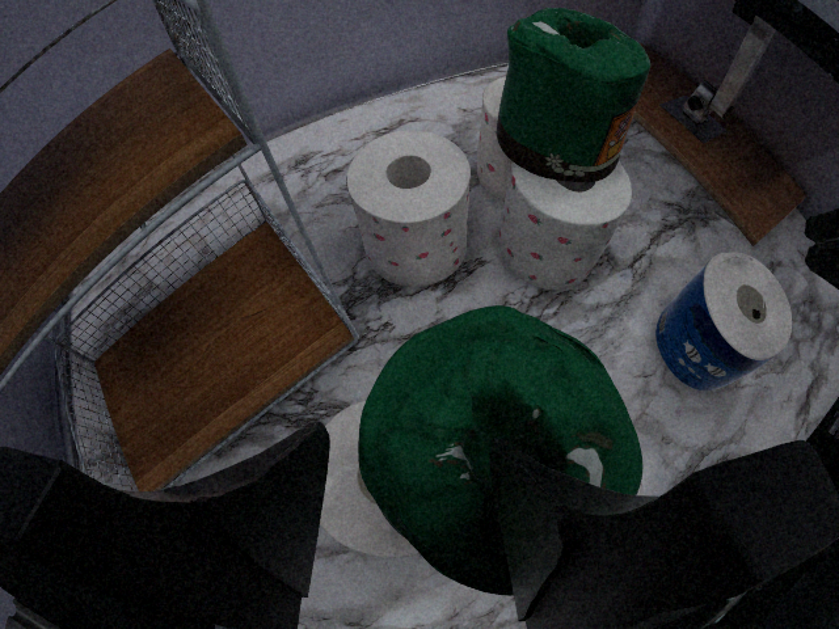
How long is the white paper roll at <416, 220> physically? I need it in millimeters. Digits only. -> 155
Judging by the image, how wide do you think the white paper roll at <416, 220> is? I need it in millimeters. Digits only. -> 98
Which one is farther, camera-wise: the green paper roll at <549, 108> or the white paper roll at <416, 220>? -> white paper roll
